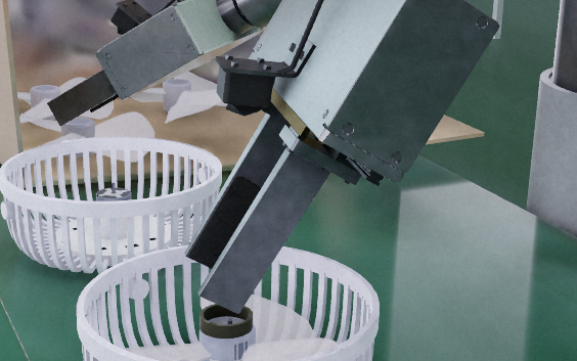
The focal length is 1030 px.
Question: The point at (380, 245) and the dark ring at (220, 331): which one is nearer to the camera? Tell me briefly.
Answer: Looks like the dark ring at (220, 331).

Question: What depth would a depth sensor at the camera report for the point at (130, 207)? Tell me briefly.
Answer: It's about 68.9 centimeters away.

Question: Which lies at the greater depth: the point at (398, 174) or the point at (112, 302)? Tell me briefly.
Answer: The point at (112, 302) is more distant.

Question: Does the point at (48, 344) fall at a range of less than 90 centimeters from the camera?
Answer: yes

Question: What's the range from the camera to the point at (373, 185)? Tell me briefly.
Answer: The depth is 92.0 centimeters.

